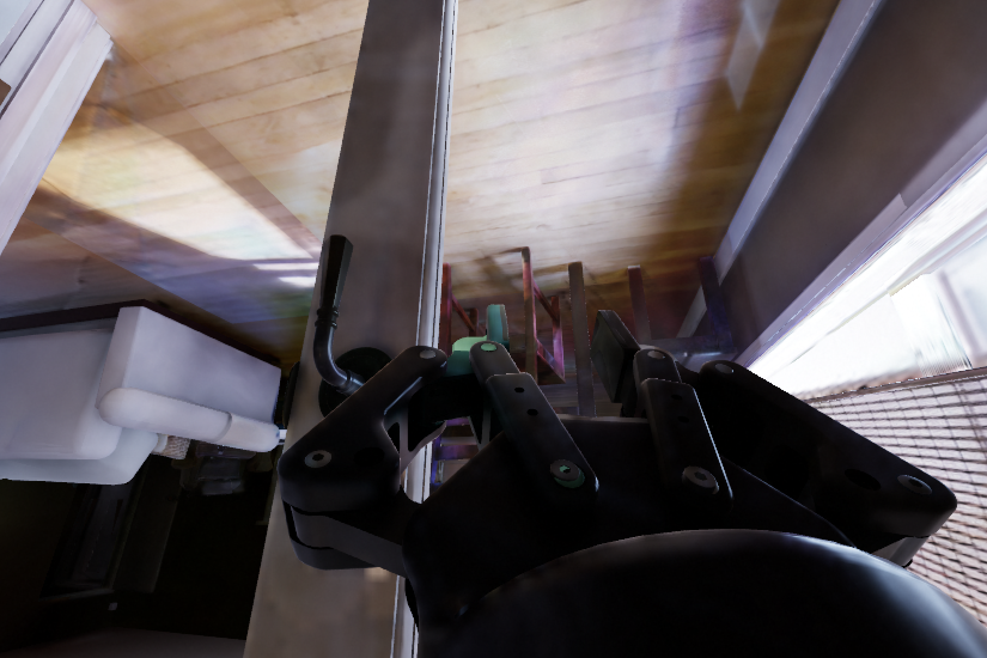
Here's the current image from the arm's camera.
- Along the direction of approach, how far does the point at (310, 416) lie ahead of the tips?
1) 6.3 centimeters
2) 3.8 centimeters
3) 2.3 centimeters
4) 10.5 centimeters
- 4
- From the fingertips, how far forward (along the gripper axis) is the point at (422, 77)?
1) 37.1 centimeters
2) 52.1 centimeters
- 1
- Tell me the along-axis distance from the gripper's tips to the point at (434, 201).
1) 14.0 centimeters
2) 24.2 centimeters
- 2
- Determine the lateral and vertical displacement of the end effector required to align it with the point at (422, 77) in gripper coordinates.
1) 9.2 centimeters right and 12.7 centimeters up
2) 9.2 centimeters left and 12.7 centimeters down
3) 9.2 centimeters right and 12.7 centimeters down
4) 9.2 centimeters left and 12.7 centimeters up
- 4
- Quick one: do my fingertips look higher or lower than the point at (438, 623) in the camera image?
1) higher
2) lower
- 1
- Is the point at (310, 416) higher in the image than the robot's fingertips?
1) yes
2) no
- 2
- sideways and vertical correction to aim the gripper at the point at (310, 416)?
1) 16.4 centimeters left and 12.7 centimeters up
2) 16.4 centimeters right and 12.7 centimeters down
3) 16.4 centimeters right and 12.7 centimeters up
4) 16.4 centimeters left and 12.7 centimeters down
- 4
